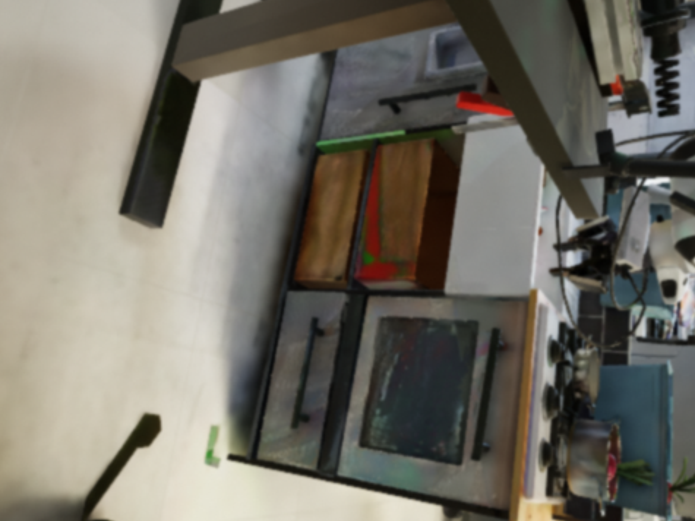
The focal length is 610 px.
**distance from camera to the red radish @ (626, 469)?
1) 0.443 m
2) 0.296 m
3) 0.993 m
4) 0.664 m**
3)

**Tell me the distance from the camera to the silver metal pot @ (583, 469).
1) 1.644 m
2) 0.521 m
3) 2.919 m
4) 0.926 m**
4)

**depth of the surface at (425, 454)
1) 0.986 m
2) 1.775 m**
1)

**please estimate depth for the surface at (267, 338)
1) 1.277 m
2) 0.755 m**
1)

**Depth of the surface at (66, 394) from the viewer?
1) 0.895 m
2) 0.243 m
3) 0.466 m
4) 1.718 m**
1)

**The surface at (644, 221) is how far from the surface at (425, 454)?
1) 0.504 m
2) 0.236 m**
1)

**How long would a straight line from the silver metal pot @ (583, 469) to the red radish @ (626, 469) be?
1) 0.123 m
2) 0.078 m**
1)

